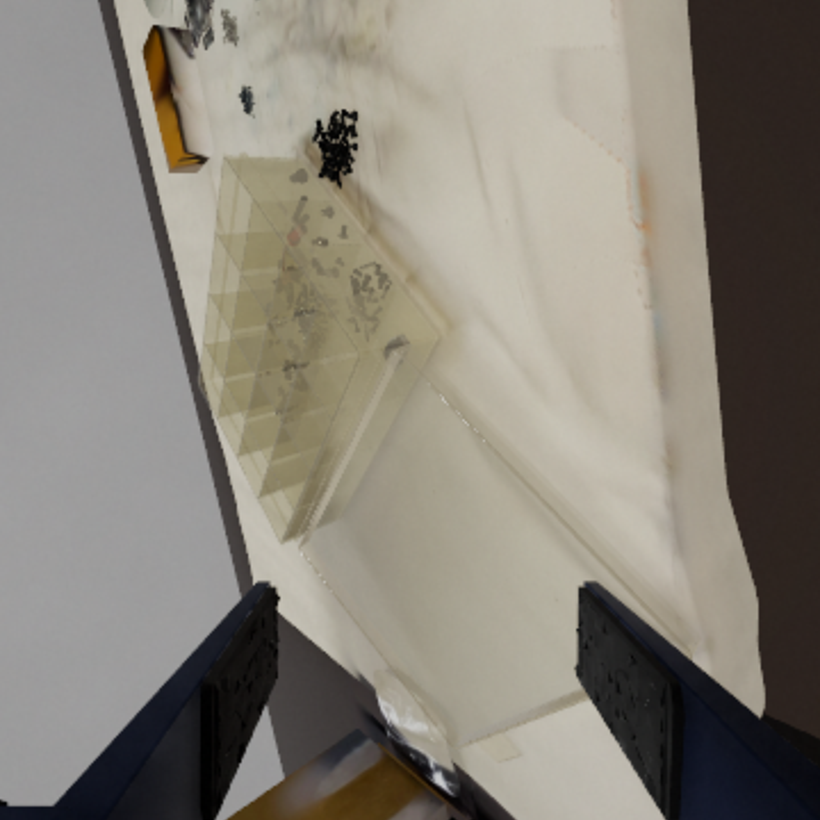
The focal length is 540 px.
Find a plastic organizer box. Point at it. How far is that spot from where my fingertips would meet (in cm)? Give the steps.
Where the fingertips would meet: at (427, 632), depth ≈ 14.7 cm
Plastic organizer box: at (374, 477), depth ≈ 35.9 cm
Forward = object depth − fingertip depth = 35.9 − 14.7 = 21.2 cm
Right of the fingertips ≈ -2.4 cm
Down from the fingertips ≈ -1.6 cm
Straight-line distance = √(forward² + right² + down²) = √(21.2² + (-2.4)² + (-1.6)²) = 21.4 cm
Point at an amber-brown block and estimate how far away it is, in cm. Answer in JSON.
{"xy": [185, 101], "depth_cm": 48.6}
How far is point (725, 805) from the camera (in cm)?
8.3
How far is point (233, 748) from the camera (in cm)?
10.7
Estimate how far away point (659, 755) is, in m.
0.098
